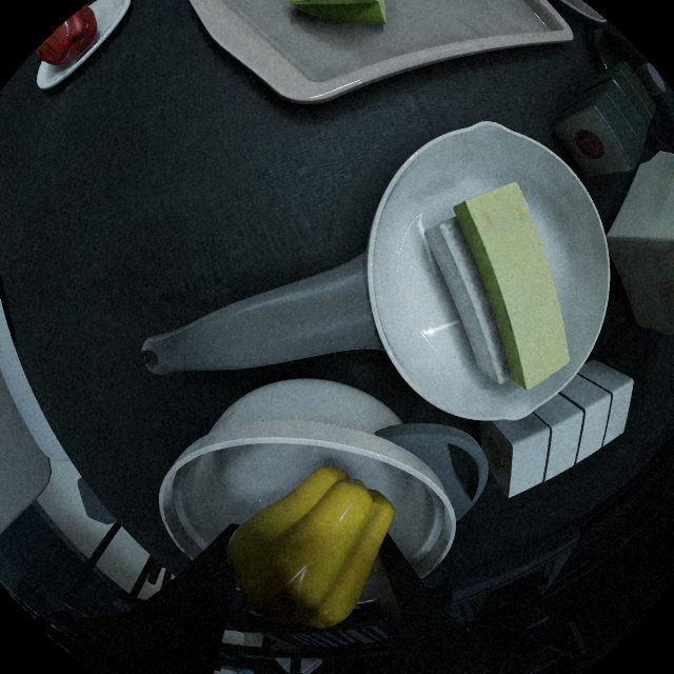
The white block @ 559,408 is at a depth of 108 mm.
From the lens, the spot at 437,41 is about 85 mm away.
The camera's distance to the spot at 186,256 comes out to 118 mm.
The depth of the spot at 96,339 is 128 mm.
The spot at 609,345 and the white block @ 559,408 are 78 mm apart.
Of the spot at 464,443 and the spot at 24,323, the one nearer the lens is the spot at 464,443.
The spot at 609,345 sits 129 mm from the camera.
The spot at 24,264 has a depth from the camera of 114 mm.
